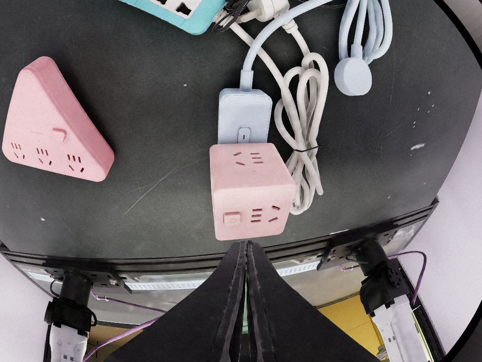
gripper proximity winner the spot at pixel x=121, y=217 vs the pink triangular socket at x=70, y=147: The pink triangular socket at x=70, y=147
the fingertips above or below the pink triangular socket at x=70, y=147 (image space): Below
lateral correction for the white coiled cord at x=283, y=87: Right
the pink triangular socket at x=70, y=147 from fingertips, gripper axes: 15.8 cm to the left, then 3.8 cm up, then 6.7 cm forward
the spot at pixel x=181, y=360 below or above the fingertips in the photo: Below
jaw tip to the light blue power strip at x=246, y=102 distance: 11.8 cm
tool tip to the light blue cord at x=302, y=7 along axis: 8.1 cm
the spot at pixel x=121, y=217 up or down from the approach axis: Down
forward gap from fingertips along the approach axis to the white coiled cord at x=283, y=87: 11.4 cm
